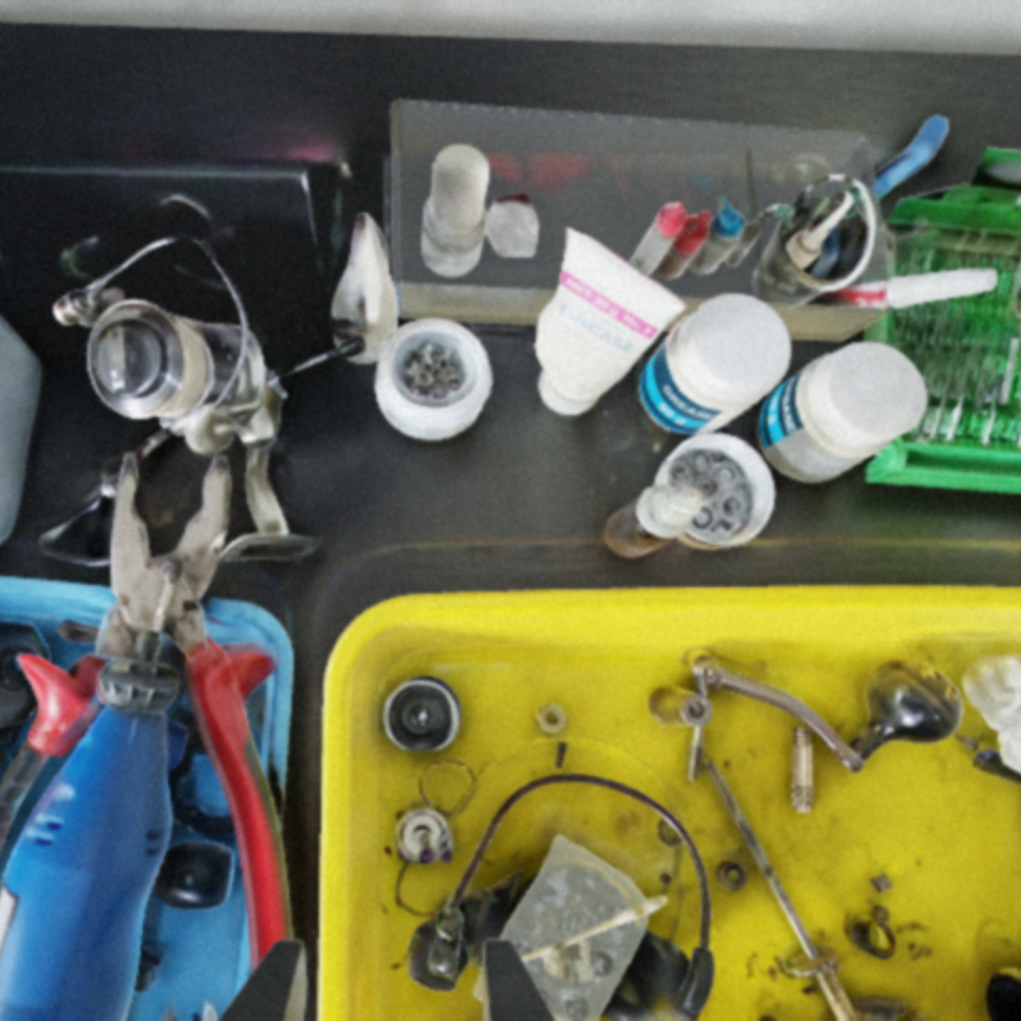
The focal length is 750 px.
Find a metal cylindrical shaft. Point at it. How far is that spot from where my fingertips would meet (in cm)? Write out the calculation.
Where the fingertips would meet: pixel (394, 965), depth: about 11.2 cm
Metal cylindrical shaft: pixel (800, 747), depth: about 31.1 cm
Ahead = object depth - fingertip depth = 31.1 - 11.2 = 19.9 cm
Right of the fingertips: about 15.6 cm
Down from the fingertips: about 3.0 cm
Distance = sqrt(ahead^2 + right^2 + down^2) = sqrt(19.9^2 + 15.6^2 + 3.0^2) = 25.5 cm
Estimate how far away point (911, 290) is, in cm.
31.4
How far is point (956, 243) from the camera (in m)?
0.364
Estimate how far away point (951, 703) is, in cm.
29.2
